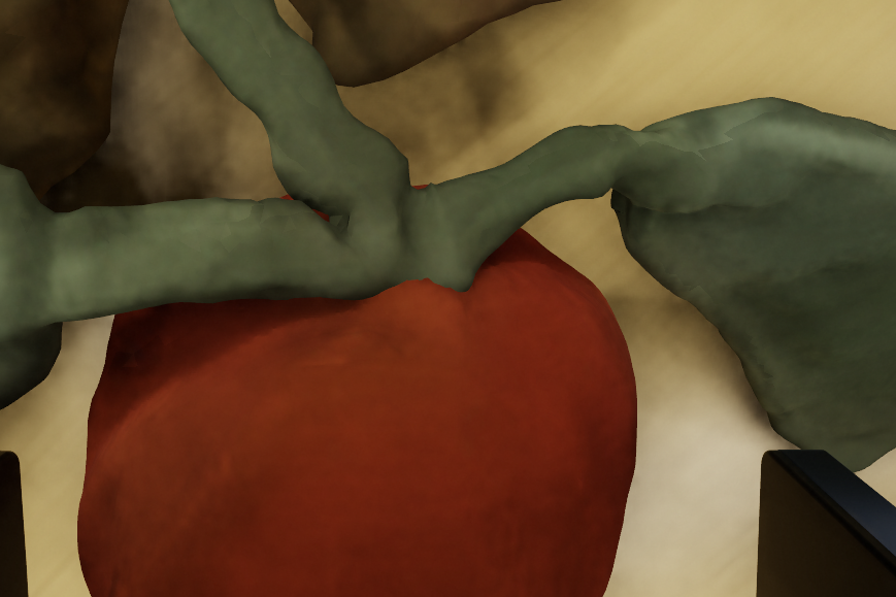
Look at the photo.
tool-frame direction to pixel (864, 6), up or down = up
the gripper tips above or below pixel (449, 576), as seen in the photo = above
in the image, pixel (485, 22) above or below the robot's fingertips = above
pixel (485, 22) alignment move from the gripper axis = right by 0.5 inches, up by 2.5 inches
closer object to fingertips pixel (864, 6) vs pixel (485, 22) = pixel (485, 22)
